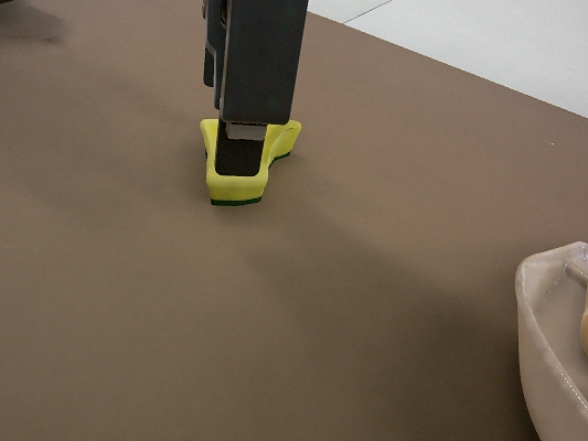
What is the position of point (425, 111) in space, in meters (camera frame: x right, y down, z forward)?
(0.104, -0.086, 0.421)

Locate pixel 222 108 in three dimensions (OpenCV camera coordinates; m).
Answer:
(-0.028, -0.044, 0.209)

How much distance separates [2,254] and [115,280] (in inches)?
2.13

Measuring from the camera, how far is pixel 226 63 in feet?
0.65

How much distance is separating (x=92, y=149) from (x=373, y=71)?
0.838ft

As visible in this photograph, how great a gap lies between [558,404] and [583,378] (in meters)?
0.08

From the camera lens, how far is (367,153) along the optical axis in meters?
0.36

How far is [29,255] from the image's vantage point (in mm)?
250

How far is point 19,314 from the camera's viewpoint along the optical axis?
0.23m

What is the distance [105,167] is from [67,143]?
1.28 inches

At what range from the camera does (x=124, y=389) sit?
0.21m

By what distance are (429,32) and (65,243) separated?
1.476 ft

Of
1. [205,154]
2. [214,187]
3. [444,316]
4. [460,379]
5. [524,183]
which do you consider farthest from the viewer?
[524,183]

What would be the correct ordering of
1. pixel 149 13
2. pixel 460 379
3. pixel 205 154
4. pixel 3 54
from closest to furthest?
pixel 460 379
pixel 205 154
pixel 3 54
pixel 149 13

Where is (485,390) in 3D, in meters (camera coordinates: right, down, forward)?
(0.083, 0.074, 0.230)

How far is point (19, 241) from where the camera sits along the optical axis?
0.26m

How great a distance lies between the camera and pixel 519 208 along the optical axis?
1.112 feet

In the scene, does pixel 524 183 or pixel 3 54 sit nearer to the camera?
pixel 524 183

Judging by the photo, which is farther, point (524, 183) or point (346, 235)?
point (524, 183)

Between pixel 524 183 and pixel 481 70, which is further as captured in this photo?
pixel 481 70

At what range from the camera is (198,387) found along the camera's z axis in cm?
21.1

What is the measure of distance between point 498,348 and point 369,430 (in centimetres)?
8.1

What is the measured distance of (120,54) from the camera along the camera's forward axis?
418 millimetres
